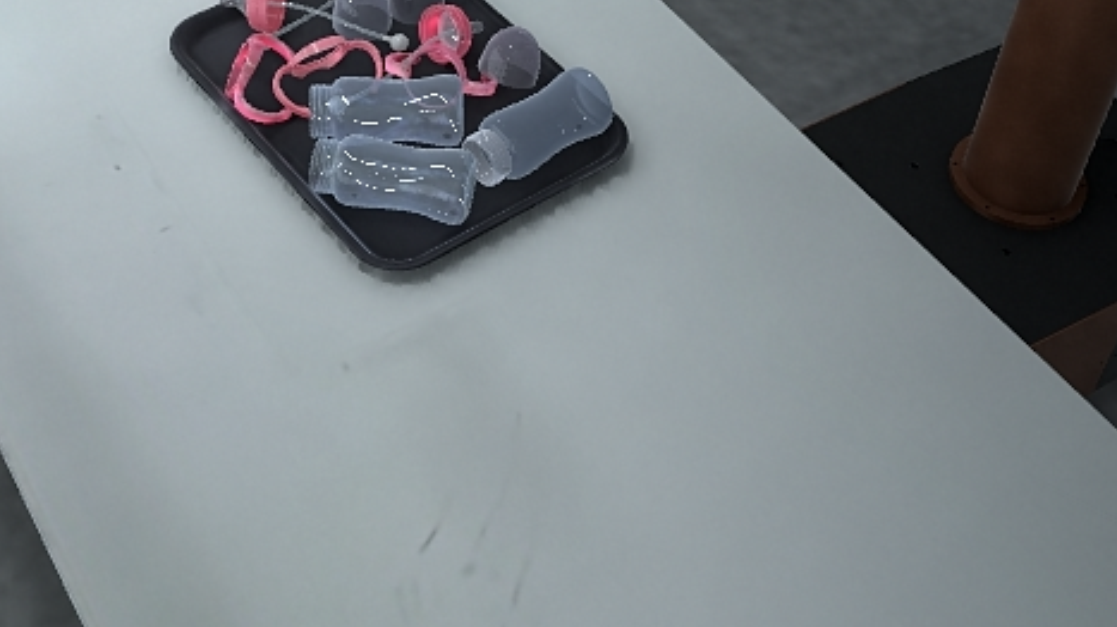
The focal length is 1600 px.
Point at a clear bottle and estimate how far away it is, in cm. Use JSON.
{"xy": [345, 106], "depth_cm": 149.2}
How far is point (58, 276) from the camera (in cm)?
140.4
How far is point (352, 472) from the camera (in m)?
1.272
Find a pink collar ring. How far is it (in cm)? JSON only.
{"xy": [271, 1], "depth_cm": 164.0}
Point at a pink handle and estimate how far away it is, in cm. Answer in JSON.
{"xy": [249, 49], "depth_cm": 154.6}
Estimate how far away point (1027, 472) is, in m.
1.304
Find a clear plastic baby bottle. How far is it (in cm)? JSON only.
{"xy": [570, 101], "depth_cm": 150.8}
